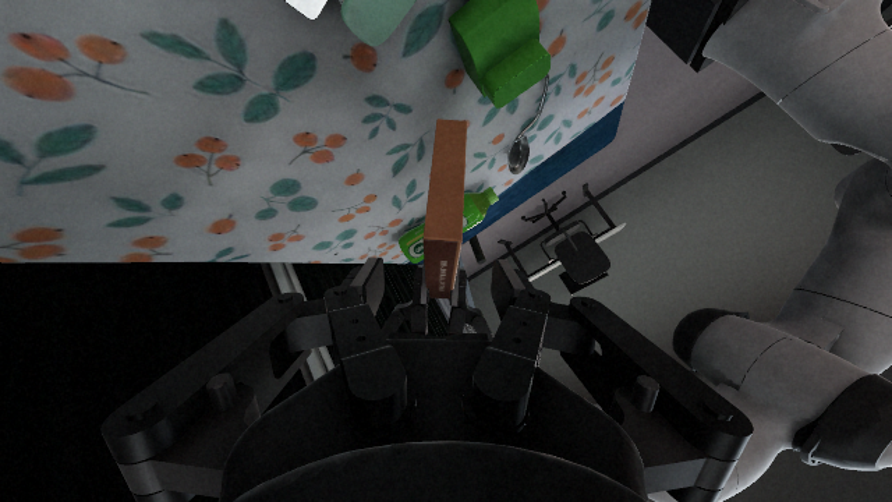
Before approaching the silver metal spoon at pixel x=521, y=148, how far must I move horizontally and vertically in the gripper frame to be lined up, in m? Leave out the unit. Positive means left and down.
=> -0.140, -0.064
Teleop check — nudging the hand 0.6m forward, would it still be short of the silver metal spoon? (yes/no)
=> no
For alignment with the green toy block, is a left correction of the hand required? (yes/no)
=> no
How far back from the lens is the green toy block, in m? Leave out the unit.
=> 0.247
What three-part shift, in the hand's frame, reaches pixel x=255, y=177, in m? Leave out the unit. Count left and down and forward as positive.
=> 0.182, -0.037, 0.158
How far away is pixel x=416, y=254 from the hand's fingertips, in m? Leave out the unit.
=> 0.410
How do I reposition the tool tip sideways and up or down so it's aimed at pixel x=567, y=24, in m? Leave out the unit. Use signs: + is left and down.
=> -0.140, -0.190
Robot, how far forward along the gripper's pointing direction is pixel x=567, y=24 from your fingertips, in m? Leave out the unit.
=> 0.226
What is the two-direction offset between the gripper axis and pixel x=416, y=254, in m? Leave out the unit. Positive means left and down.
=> 0.045, 0.130
